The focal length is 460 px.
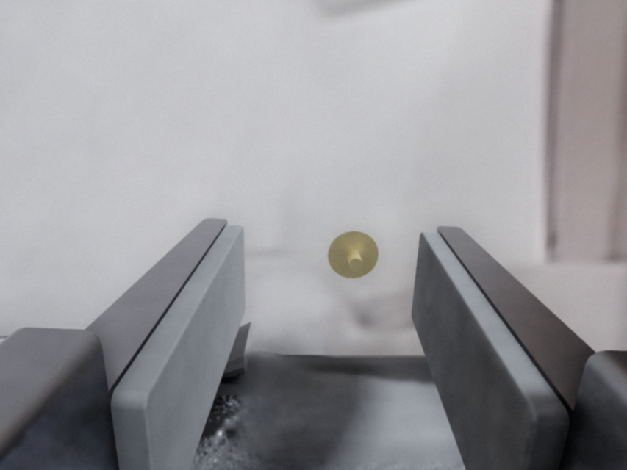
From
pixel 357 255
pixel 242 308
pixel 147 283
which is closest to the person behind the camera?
pixel 147 283

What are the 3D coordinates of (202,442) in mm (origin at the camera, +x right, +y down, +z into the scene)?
(-21, 40, 89)

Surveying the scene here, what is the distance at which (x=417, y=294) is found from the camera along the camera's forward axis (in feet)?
0.274

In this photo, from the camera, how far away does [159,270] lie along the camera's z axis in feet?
0.201

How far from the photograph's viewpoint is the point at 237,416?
9.2 centimetres

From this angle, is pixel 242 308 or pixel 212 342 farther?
pixel 242 308

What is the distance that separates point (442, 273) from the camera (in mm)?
67

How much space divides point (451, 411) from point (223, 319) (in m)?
0.034

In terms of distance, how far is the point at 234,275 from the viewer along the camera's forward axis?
2.98 inches

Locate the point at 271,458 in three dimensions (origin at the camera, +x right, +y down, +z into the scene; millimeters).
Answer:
(-8, 43, 88)

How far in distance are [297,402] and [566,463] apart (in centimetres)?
6.3

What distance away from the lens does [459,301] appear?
0.191ft

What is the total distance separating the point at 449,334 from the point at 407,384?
39 millimetres

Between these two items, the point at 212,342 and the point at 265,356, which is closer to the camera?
the point at 212,342

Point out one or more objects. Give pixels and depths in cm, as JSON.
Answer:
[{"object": "small gold screw", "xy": [345, 259], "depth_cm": 10.9}]

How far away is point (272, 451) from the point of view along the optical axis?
0.292 feet

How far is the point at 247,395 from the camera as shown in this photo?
0.093 meters
